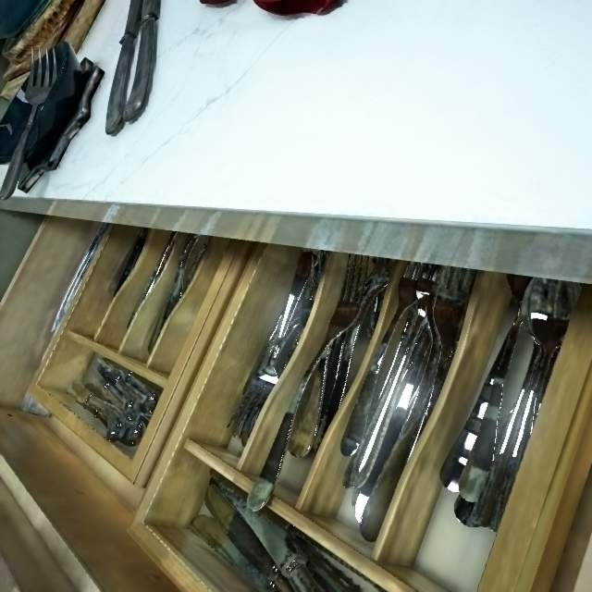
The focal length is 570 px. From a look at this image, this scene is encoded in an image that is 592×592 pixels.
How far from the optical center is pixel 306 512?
0.366 meters

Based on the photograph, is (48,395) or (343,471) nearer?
(343,471)

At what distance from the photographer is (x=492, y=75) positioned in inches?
7.60

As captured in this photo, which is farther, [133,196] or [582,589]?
[133,196]

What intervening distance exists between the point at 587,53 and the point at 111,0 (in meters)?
0.586

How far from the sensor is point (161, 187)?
0.336 m

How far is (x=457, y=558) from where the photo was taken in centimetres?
32.6

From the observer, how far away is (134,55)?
1.567ft

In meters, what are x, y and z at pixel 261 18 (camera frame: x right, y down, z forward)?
(-0.021, -0.165, 0.338)

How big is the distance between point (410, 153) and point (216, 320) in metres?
0.327

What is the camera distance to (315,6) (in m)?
0.293

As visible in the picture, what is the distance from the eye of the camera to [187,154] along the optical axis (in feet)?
1.084

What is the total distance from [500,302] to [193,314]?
1.062 feet

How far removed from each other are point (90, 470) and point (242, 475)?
311mm

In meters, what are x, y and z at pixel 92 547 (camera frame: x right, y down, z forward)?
(-0.156, 0.192, 0.436)

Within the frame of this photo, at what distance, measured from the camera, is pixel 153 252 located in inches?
27.30

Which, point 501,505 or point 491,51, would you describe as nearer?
point 491,51
